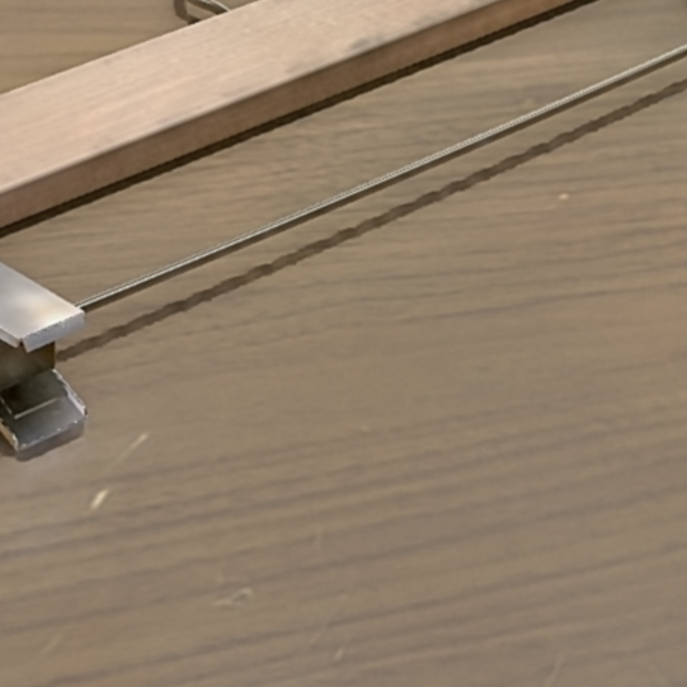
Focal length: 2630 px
What's the distance from my viewpoint to the spot at pixel (127, 514) (centimetres)? 53.1
From where this photo was taken, how far away is the spot at pixel (520, 62) (centimetres)? 64.8
how far away is the spot at pixel (55, 227) from the camera in this shot
Use centimetres. 58.1
What is the distance between the camera and the spot at pixel (136, 521) (centimetres)? 53.0
Find the distance between the spot at pixel (616, 109) and the camera. Use centimetres. 64.3
What's the depth of the spot at pixel (612, 224) in this frame (centimetres)? 61.5
please estimate depth for the spot at pixel (252, 130)
Use centimetres. 61.4
